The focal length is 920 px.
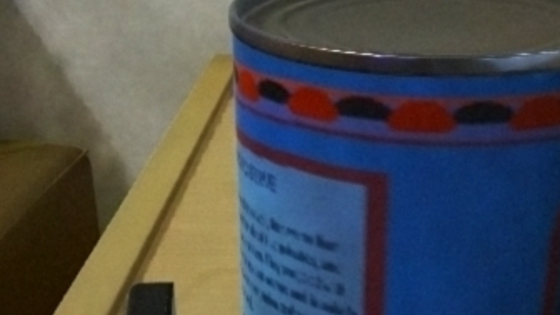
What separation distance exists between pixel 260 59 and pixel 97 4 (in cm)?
42.1

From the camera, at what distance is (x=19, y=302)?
449 millimetres

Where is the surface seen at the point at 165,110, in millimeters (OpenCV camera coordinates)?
(-71, -29, 573)

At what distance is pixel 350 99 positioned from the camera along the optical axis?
0.143 m

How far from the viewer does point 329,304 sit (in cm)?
15.8

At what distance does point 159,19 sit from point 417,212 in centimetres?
42.6

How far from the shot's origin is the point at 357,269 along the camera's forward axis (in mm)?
153

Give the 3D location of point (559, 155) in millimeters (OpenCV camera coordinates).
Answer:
(42, 0, 145)

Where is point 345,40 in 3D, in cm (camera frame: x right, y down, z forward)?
(1.1, -2.0, 16.4)

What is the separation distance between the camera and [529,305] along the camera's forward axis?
15.3 centimetres

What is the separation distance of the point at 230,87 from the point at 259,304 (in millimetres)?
341

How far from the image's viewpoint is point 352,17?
180 mm

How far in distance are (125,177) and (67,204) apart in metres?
0.084

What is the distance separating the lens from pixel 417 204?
5.73 inches

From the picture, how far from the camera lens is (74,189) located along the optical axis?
0.523 metres

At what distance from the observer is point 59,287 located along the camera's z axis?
0.502 metres

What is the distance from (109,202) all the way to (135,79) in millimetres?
88
